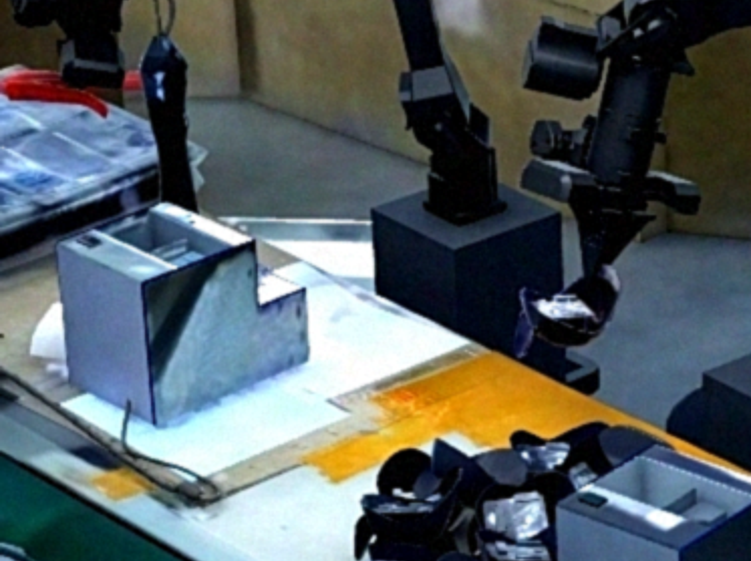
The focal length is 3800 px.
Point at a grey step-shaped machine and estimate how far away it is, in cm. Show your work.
Location: (198, 292)
Edges: (66, 347), (275, 269)
Size in the image = √((275 − 66)² + (347 − 269)²) = 223 px
Actual size ≈ 21.0 cm
Depth = focal length × actual size ÷ size in the image = 3800 × 21.0 ÷ 223 = 357.8 cm
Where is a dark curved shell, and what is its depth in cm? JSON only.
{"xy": [558, 336], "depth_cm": 340.4}
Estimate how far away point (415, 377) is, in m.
3.573
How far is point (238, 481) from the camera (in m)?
3.387
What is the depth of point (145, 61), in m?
3.503
